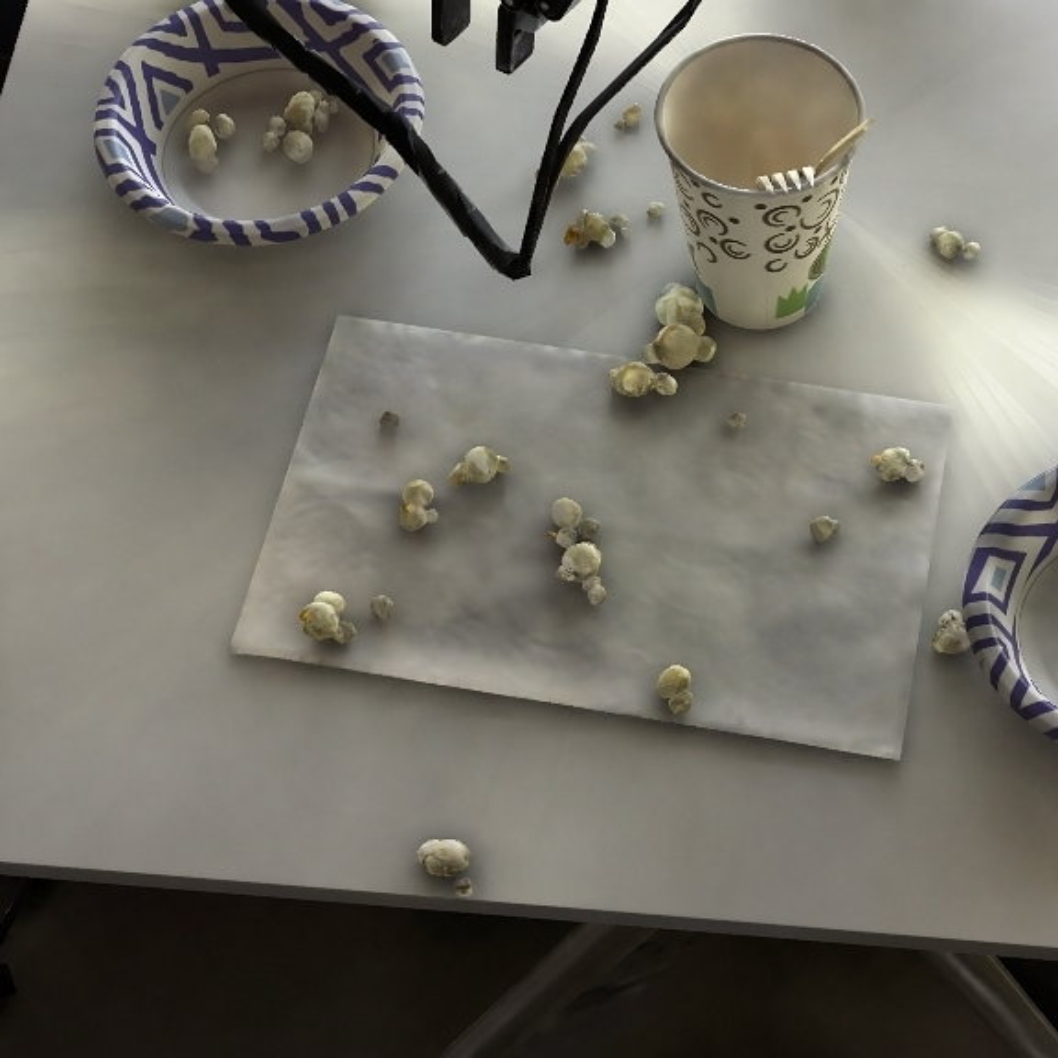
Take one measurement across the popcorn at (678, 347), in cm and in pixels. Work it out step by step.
Physical size ≈ 3.1 cm
Opposite edges: (645, 347), (715, 347)
Size in the image = 715 - 645 = 70 px
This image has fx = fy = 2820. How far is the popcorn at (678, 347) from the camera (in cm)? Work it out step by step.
Depth = focal length · physical size / size in the image = 2820 · 3.1 / 70 = 124.9 cm
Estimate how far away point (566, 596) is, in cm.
119.1
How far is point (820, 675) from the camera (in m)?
1.169
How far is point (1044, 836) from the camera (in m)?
1.131
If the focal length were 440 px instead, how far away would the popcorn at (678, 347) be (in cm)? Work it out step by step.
Depth = focal length · physical size / size in the image = 440 · 3.1 / 70 = 19.5 cm
